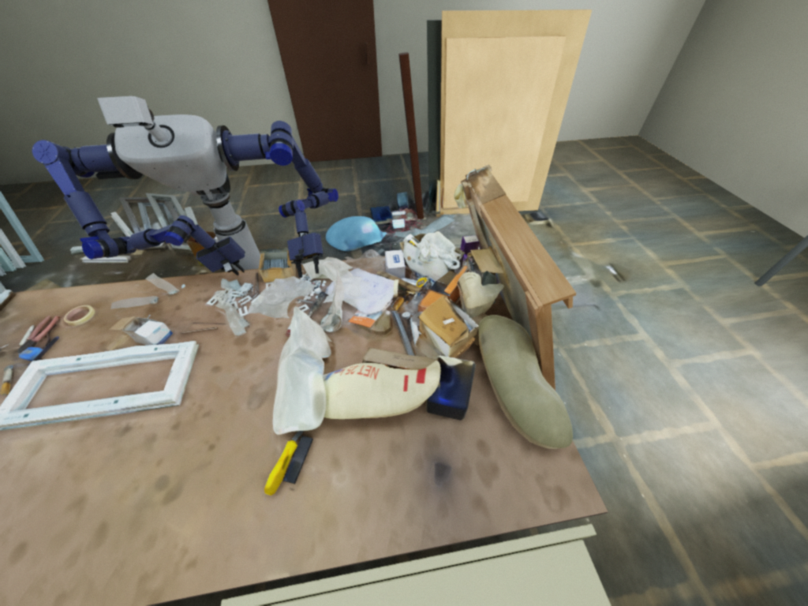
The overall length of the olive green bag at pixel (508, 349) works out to 1.5 ft.
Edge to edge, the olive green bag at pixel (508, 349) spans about 0.5 ft.
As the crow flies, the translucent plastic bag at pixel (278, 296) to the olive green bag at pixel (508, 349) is 3.2 ft.
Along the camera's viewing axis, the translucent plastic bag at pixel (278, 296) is 4.6 ft out.
